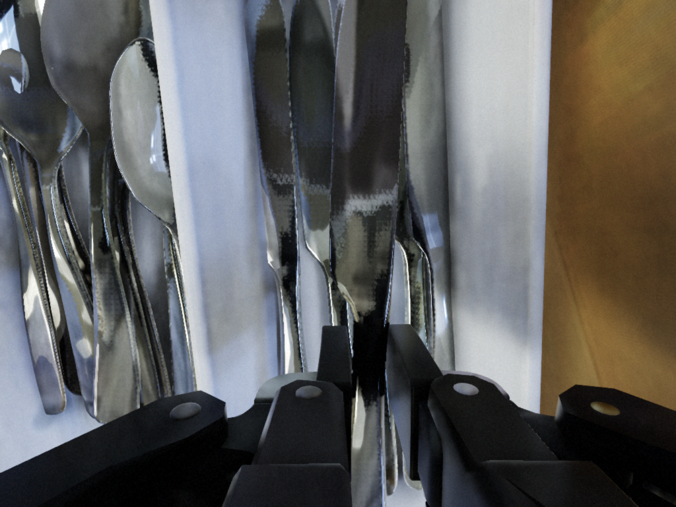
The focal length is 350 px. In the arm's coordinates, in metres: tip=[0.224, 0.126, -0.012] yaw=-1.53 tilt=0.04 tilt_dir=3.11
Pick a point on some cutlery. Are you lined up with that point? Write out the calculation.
Cutlery: pixel (47, 360)
Where the gripper would land: (357, 311)
Gap right in the picture: about -0.125 m
Gap up in the picture: about -0.016 m
Picture right, in the arm's axes = (cos(yaw), sin(yaw)) = (cos(-1.53), sin(-1.53)) = (0.041, -0.999)
Picture up, in the arm's axes = (-sin(yaw), cos(yaw)) = (0.999, 0.041)
Move = gap right * picture right + gap up * picture up = -0.125 * (0.041, -0.999) + (-0.016) * (0.999, 0.041) = (-0.021, 0.124) m
New position = tip + move = (0.224, 0.126) + (-0.021, 0.124) = (0.203, 0.250) m
Distance to move = sqrt((-0.021)^2 + 0.124^2) = 0.126 m
Lined up (within 0.02 m)? 0.126 >= 0.02, so no
